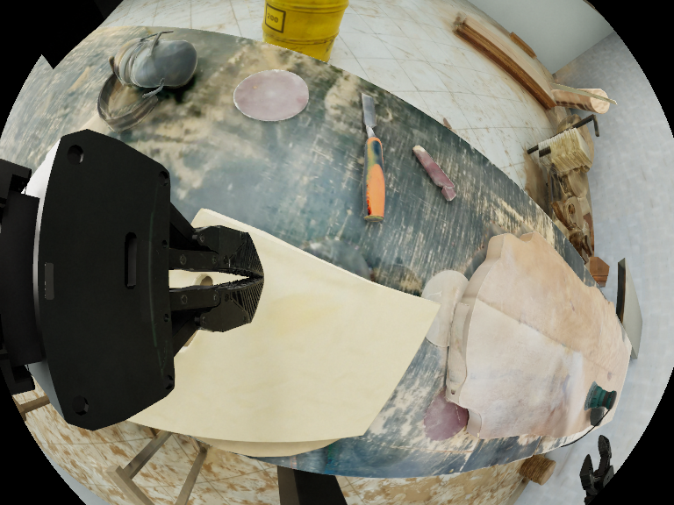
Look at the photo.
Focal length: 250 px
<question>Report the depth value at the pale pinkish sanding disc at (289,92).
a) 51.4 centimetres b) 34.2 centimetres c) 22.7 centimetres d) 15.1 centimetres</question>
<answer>b)</answer>
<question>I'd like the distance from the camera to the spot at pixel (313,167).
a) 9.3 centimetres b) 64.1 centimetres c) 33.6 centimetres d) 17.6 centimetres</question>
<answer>c)</answer>
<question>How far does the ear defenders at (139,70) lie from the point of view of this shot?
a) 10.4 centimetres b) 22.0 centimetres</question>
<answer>b)</answer>
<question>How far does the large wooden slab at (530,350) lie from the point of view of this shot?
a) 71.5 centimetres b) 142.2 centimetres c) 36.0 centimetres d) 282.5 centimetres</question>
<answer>c)</answer>
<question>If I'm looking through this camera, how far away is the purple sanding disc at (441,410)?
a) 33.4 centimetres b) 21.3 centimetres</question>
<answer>a)</answer>
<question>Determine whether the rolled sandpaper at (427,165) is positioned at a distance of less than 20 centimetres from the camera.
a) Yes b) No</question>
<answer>b)</answer>
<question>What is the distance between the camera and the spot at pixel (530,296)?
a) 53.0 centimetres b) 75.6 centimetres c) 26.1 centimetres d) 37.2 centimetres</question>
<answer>d)</answer>
